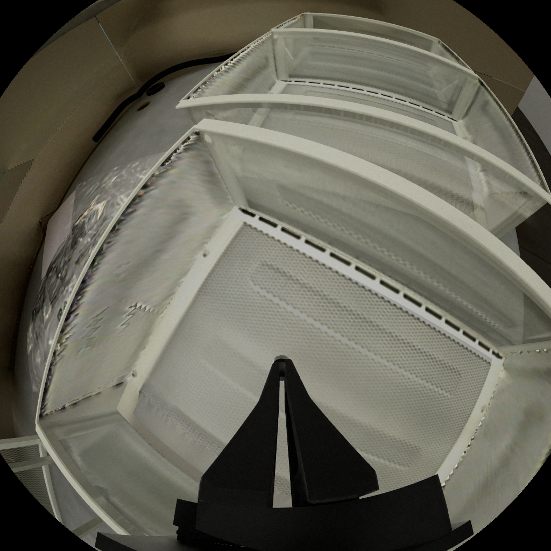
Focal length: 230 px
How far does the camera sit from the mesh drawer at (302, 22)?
282 mm.

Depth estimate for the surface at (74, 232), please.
229 mm.

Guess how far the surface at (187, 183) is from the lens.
142 mm.

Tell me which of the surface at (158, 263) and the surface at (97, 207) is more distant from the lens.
The surface at (97, 207).

